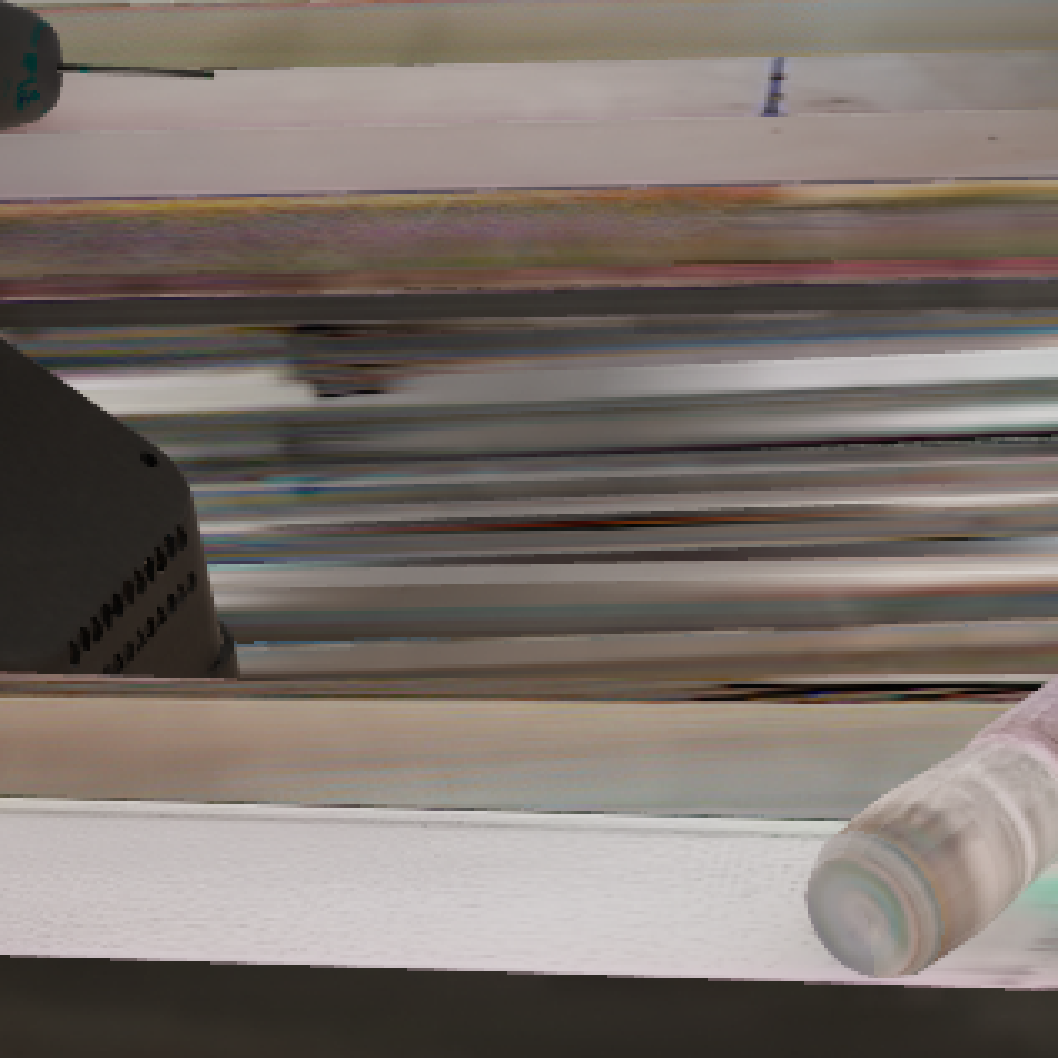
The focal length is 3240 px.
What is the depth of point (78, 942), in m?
0.800
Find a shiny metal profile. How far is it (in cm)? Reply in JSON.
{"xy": [826, 412], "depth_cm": 224.5}
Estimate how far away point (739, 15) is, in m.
1.025
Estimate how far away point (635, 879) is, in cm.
81.9
